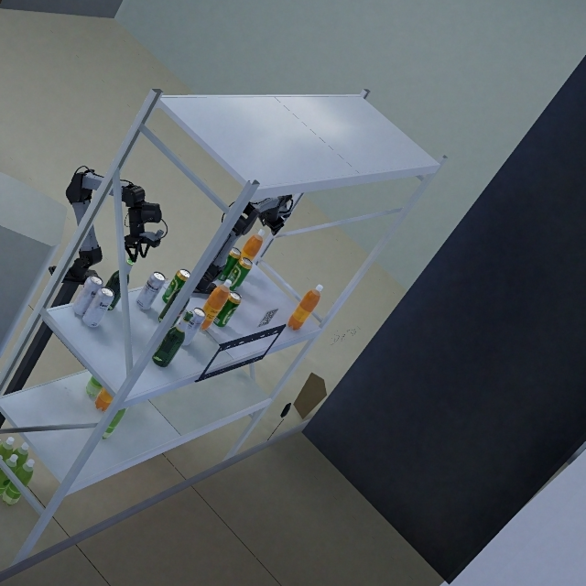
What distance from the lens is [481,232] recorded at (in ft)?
16.98

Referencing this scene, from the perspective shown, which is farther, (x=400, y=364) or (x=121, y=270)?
(x=400, y=364)

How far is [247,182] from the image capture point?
3.26 m

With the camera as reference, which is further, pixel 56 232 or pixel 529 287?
pixel 529 287

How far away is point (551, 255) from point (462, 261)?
46.1 cm

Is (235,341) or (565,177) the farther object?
(565,177)

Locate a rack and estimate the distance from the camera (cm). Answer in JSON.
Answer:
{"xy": [135, 130], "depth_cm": 347.7}

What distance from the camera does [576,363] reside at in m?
5.02

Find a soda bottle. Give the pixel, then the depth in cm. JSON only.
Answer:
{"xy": [298, 321], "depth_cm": 474.6}

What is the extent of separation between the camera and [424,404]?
5501 mm

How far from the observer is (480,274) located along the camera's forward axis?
205.22 inches

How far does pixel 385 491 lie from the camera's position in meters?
5.72

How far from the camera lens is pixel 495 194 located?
200.85 inches

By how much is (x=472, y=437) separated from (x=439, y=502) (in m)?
0.43

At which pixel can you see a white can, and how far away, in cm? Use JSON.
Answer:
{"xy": [96, 284], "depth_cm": 395.0}

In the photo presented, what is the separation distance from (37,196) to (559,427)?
10.175 ft

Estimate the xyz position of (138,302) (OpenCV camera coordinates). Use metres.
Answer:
(-0.631, 0.039, 4.262)

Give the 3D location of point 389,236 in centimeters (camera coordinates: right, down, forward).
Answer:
(43.4, -25.3, 468.3)

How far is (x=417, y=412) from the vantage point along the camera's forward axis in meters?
5.53

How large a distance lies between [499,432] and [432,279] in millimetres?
848
